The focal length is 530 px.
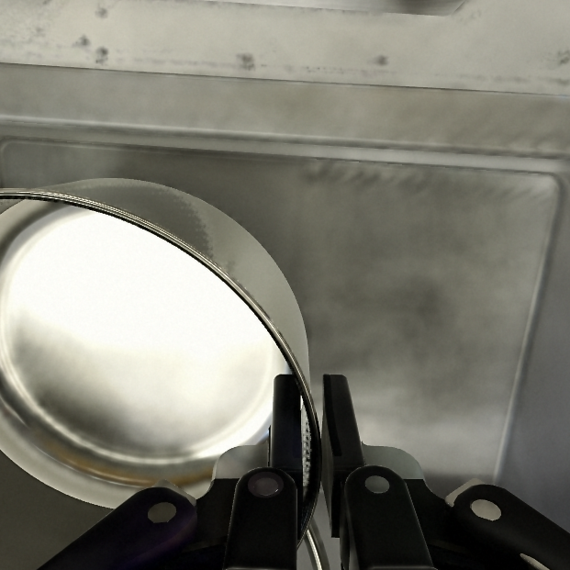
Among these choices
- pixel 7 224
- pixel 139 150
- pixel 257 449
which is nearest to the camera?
pixel 257 449

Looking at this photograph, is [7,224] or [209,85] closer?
[209,85]

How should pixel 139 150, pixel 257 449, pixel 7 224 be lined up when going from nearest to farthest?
pixel 257 449 < pixel 7 224 < pixel 139 150

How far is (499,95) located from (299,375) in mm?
76

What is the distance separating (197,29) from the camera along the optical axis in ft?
0.394

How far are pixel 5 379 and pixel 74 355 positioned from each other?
29 millimetres

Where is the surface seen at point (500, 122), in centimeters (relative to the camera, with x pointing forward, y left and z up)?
(11.8, -4.8, 3.6)

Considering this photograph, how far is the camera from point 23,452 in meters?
0.193

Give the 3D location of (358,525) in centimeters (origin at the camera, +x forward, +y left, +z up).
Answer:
(9.2, -1.3, -4.2)

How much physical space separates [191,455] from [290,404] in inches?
3.41

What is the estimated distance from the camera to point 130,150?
19.5 centimetres

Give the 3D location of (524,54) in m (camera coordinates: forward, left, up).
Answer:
(0.116, -0.052, 0.050)

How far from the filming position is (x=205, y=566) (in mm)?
96

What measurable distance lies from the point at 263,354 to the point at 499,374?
0.096m

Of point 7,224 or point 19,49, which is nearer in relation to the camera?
point 19,49

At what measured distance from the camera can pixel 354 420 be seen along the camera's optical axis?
124mm

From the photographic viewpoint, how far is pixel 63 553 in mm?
87

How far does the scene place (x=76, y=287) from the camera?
181 mm

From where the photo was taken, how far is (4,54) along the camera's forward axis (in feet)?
0.411

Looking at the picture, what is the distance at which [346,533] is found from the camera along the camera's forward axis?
10.5cm

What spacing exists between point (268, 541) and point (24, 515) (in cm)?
12.7

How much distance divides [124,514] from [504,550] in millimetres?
65
